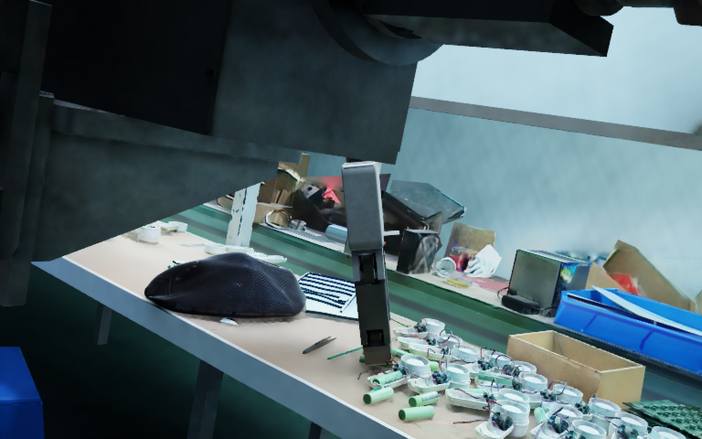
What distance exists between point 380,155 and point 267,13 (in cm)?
14.7

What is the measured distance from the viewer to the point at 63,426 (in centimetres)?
208.1

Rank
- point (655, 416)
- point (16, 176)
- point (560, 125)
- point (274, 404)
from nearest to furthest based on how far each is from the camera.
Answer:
point (16, 176), point (655, 416), point (560, 125), point (274, 404)

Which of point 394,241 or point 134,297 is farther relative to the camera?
point 134,297

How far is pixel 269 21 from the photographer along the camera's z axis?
1.318 feet

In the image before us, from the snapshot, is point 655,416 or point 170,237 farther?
point 170,237

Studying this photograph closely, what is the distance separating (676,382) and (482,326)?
40.4cm

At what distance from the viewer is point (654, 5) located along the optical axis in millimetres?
321

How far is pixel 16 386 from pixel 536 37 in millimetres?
1212

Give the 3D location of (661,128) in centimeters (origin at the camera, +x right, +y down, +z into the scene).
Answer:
(63.8, -18.7, 143.2)

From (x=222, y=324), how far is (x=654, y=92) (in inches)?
39.37

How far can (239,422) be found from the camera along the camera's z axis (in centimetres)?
233.4

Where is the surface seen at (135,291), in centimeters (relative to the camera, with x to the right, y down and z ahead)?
(-36.0, 12.0, 116.3)

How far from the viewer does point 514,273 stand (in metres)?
1.711

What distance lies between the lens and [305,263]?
186.7 cm

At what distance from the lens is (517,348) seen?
3.571ft

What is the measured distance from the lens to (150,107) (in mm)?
420
